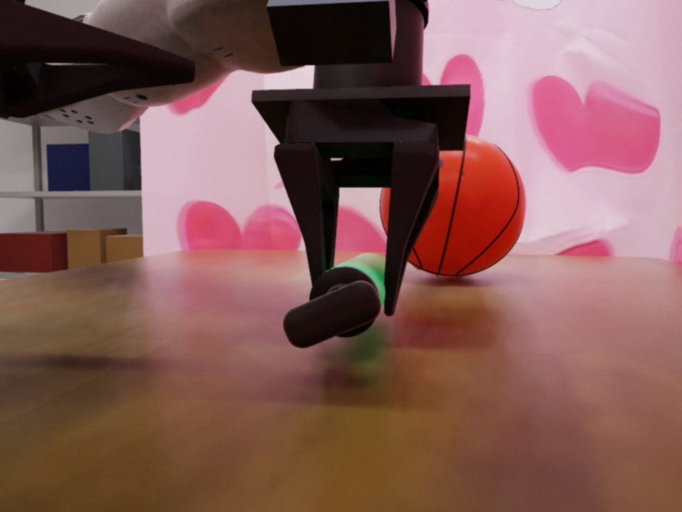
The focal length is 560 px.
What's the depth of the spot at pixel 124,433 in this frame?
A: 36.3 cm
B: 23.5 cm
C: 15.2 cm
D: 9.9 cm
C
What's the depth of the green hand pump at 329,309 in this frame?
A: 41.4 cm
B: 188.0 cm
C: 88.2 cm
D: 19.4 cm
D
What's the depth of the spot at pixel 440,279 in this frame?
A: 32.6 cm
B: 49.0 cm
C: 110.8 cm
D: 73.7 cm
B
